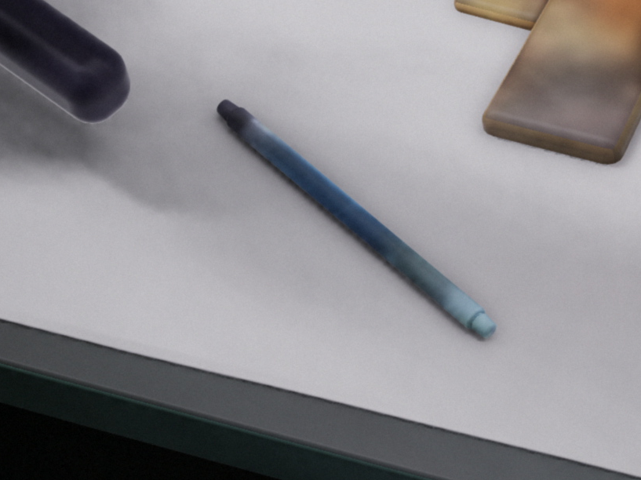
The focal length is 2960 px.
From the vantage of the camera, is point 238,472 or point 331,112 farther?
point 238,472

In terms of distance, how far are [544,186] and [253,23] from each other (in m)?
0.126

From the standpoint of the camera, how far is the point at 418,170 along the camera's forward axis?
3.192ft

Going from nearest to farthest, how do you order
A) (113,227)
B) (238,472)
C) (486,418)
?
(486,418)
(113,227)
(238,472)

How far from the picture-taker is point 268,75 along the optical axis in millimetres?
1005

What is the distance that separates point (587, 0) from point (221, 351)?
175mm

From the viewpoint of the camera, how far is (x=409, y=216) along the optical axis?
3.159 feet

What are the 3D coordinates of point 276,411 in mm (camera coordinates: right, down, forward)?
(-14, 54, 928)

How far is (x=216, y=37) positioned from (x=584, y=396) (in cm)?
19.7

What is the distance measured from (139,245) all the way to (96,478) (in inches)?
32.43

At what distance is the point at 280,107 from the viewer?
3.269ft

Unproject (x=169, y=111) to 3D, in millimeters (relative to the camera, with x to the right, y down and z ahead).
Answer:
(-51, -43, 1002)

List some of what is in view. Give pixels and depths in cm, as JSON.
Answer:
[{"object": "pen", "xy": [334, 204], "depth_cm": 96.2}]

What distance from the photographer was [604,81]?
972mm

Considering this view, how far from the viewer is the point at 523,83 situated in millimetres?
977

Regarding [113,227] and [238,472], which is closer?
[113,227]

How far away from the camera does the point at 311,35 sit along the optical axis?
3.323 feet

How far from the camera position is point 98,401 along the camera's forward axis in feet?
3.113
